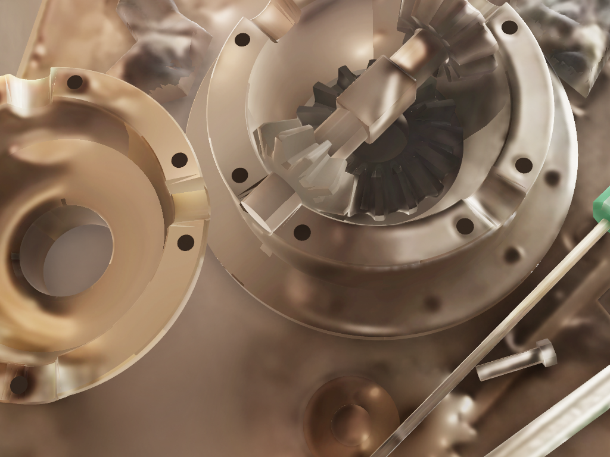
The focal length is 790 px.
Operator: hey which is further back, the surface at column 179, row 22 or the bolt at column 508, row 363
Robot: The surface at column 179, row 22.
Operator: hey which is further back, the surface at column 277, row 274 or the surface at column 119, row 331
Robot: The surface at column 277, row 274.
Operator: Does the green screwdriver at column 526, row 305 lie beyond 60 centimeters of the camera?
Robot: No.
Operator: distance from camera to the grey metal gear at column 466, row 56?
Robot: Around 38 centimeters.
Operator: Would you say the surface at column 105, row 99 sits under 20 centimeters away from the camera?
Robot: No.
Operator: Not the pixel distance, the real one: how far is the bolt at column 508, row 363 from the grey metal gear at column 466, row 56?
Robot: Around 15 centimeters.
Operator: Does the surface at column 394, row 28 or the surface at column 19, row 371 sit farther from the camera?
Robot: The surface at column 394, row 28.
